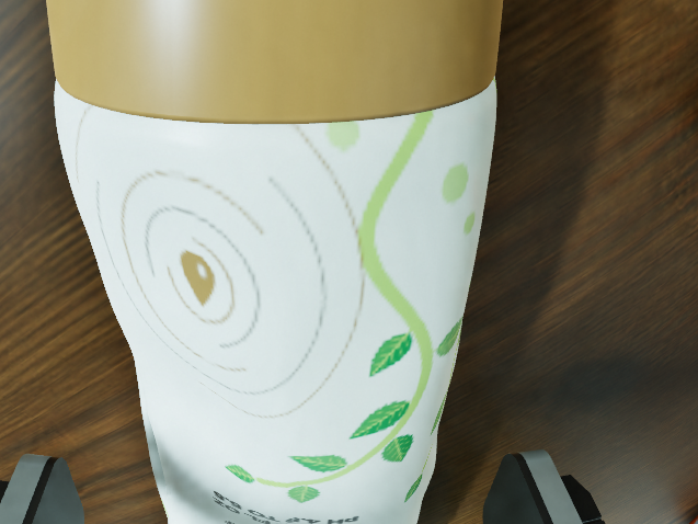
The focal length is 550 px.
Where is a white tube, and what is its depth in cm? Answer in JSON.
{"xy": [298, 329], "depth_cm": 4.9}
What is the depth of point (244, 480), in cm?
7.4
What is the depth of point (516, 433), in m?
0.121
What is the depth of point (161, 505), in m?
0.133
